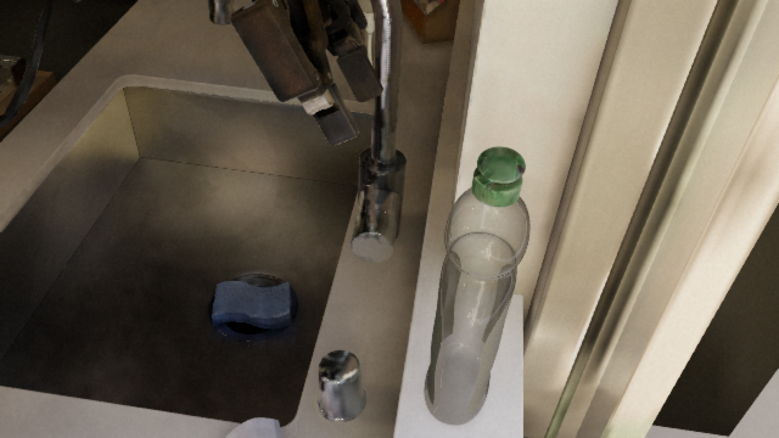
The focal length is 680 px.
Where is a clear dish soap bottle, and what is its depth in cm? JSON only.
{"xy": [478, 268], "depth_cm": 41.5}
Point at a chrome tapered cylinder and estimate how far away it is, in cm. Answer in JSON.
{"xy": [337, 375], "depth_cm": 60.5}
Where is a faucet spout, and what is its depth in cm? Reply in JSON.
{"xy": [390, 9], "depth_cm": 63.3}
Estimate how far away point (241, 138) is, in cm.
112.9
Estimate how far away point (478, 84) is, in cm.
49.4
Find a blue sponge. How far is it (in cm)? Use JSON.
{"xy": [267, 313], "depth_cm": 93.8}
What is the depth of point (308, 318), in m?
0.953
